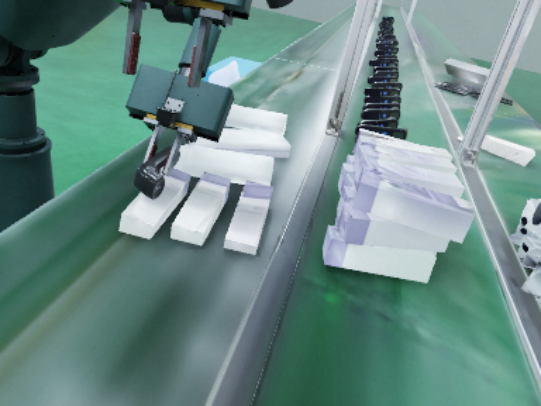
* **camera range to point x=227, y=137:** 100.3 centimeters.
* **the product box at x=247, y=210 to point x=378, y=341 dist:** 28.4 centimeters.
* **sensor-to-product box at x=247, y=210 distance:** 73.1 centimeters.
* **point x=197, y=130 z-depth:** 70.5 centimeters.
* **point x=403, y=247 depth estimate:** 68.9 centimeters.
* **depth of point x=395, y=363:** 54.5 centimeters.
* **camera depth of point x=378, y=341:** 57.1 centimeters.
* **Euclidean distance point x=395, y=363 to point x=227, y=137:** 61.8 centimeters.
